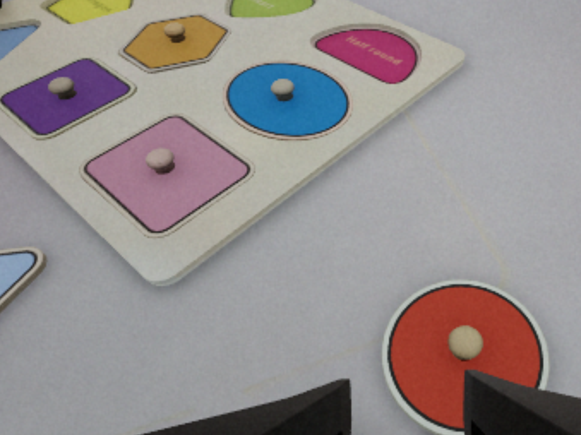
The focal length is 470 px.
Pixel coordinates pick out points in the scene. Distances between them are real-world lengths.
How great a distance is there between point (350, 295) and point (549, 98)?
177 mm

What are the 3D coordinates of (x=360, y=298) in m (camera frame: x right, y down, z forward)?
(0.033, 0.035, 0.202)

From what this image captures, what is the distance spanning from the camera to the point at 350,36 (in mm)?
332

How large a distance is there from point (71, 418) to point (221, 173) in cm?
12.4

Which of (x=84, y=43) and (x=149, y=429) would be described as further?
(x=84, y=43)

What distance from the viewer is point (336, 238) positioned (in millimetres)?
225

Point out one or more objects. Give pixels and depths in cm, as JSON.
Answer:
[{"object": "shape puzzle board", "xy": [304, 14], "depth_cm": 35.5}]

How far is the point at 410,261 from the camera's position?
0.21 m

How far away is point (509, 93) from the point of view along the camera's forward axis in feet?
0.88

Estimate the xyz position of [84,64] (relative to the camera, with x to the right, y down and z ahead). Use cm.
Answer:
(-12.2, -9.8, 35.3)

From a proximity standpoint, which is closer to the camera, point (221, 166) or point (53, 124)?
point (221, 166)

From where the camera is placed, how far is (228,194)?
25.1 cm

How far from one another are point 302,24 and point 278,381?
0.839ft

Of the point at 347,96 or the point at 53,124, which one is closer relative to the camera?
the point at 347,96

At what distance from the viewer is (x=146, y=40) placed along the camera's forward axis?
362 mm

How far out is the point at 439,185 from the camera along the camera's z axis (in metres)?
0.23

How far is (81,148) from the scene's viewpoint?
11.66 inches

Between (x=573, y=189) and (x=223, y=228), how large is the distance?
175 millimetres
